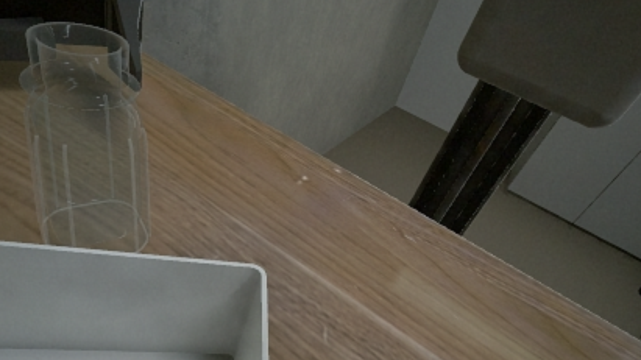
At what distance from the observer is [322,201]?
0.839ft

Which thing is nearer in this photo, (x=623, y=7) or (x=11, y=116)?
(x=11, y=116)

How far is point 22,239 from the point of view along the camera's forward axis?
0.17 m

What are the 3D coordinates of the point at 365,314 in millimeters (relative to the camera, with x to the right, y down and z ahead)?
(23, 69, 191)

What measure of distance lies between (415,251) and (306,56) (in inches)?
47.81

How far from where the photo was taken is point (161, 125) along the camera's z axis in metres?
0.27

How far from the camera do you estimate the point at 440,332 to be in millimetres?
196

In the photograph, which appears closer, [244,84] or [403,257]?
[403,257]

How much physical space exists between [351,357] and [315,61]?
1367mm

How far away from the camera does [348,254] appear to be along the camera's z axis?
22.2cm

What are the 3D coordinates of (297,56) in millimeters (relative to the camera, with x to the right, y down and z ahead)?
(-79, -420, 1294)

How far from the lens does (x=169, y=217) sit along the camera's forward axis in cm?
20.5

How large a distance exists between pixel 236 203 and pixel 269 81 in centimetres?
104.7

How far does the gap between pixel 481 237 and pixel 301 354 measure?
6.139 ft

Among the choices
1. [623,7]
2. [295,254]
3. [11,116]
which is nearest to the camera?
[295,254]

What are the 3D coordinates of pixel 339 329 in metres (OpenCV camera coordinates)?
(0.009, 0.072, 0.179)

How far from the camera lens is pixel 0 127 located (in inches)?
8.80

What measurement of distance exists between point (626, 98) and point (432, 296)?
0.29 meters

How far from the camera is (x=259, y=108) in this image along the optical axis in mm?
1246

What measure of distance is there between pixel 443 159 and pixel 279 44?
0.78 meters

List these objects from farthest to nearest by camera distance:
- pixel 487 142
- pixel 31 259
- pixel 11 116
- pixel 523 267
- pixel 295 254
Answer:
pixel 523 267 → pixel 487 142 → pixel 11 116 → pixel 295 254 → pixel 31 259

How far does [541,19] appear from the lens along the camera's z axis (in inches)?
13.71

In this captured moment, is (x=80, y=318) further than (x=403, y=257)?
No
